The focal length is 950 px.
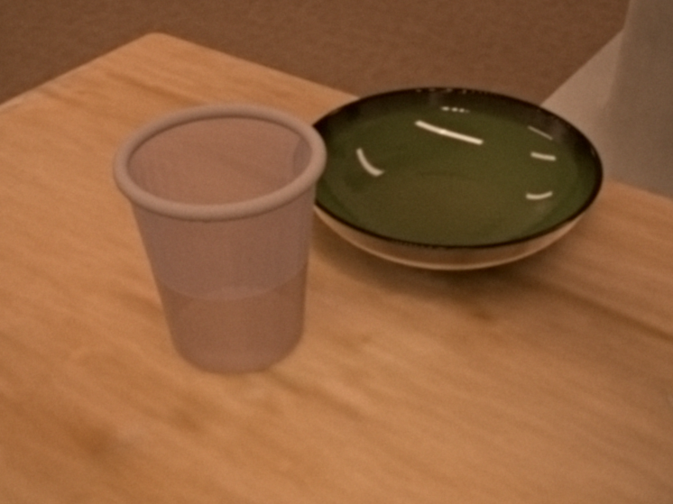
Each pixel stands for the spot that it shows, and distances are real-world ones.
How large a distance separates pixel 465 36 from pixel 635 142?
101.6cm

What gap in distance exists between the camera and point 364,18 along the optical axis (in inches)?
78.22

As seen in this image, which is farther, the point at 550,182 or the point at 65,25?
the point at 65,25

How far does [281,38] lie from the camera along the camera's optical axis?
191.4 centimetres

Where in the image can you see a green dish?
(419, 149)

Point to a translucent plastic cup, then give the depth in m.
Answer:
[193, 207], 0.435 m

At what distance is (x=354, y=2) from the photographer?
81.01 inches

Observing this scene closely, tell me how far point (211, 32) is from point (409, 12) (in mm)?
421

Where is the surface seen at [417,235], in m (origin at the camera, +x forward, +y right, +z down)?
(0.609, 0.052, -0.010)

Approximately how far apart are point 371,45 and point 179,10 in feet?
1.47

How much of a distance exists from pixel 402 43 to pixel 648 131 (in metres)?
1.02

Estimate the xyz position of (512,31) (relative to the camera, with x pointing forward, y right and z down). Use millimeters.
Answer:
(1924, 359, -450)

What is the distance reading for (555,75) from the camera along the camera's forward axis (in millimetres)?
1763

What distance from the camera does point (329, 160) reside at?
65.2 centimetres

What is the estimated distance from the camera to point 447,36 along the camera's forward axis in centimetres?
190.8

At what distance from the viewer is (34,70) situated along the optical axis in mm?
1813

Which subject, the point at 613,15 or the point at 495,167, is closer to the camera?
the point at 495,167

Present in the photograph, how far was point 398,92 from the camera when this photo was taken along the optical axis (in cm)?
68.7

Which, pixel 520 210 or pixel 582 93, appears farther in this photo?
pixel 582 93
